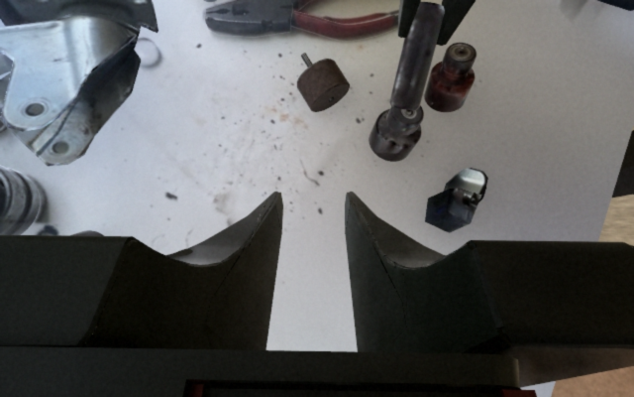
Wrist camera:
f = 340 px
Is the angular metallic fitting at (450, 208) on the left or right of the gripper as seen in the photo?
A: right
B: left
A

aligned with the red handled pliers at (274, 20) within 0.85 inches?
A: No
B: Yes
A

Find the depth of the brown cylinder at (317, 76).
A: 10.2 inches
B: 5.3 inches
A

How big is the sideways gap from the hand to the dark grey pin, and which way?
A: left 1.6 inches
B: right 1.6 inches
B

How far should the hand move laterally to line up with the red-brown stepped cylinder at (448, 94)?
A: left 4.1 inches
B: right 4.1 inches
B

